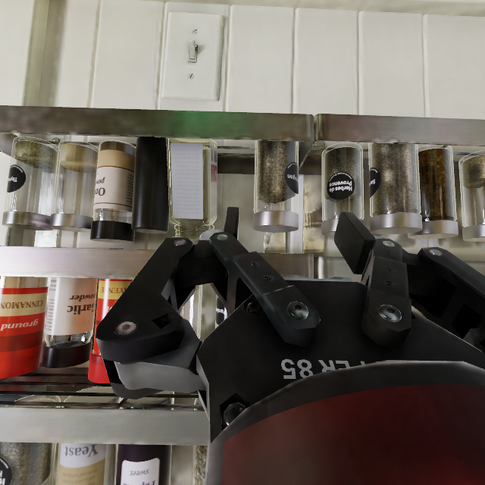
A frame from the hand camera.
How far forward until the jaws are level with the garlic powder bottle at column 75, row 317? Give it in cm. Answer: about 2.6 centimetres
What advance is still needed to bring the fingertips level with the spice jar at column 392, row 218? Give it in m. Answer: about 0.053 metres
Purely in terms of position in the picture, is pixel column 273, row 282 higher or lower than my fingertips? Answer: lower
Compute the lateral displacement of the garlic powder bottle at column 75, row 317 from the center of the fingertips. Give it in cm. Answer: 19.1 centimetres left
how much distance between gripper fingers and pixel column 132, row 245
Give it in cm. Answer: about 20.8 centimetres
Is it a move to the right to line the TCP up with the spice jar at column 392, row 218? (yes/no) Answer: yes
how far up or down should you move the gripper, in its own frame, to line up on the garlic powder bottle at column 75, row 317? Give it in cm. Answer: 11.8 centimetres down
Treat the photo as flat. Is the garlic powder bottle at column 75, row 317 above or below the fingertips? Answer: below
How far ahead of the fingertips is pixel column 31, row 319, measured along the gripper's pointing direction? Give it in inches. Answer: about 1.0 inches
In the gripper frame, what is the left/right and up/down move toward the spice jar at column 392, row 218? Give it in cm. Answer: 10.3 centimetres right; 2.4 centimetres down
